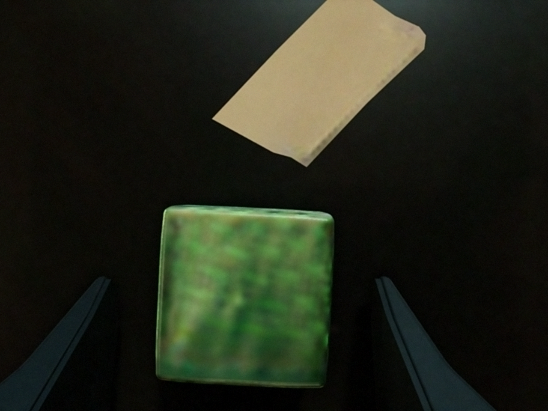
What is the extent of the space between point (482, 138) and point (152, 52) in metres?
0.074

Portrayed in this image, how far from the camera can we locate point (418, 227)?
131 millimetres

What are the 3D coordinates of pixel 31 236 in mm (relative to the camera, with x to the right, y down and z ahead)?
(-53, 7, 131)

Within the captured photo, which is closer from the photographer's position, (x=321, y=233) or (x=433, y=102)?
(x=321, y=233)

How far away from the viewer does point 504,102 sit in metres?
0.131

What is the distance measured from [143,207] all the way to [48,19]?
0.149 feet

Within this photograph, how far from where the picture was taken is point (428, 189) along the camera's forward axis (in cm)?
13.1

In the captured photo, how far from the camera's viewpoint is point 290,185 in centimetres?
13.1

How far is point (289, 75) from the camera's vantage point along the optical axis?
0.428ft

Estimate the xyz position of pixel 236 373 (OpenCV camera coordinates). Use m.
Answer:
(-0.006, 0.028, 0.101)

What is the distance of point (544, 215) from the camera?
0.131 meters

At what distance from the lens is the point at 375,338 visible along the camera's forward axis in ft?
0.389

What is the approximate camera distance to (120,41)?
131 millimetres

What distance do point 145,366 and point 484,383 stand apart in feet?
0.242

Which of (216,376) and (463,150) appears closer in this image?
(216,376)

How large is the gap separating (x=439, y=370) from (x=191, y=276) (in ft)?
0.139
